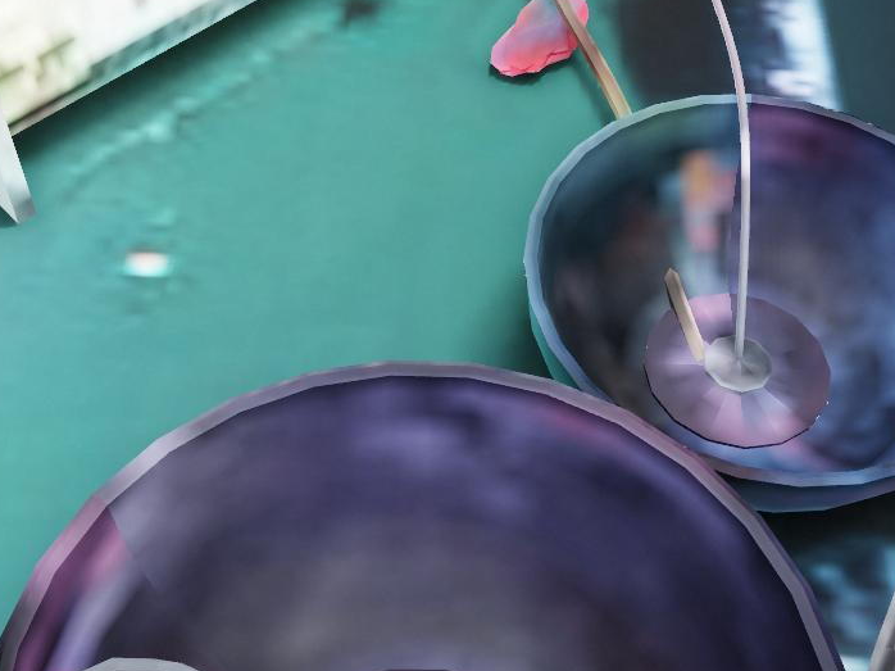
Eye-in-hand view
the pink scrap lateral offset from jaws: right 0.9 inches
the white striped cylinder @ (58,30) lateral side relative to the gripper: left
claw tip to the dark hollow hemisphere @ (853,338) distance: 5.1 inches
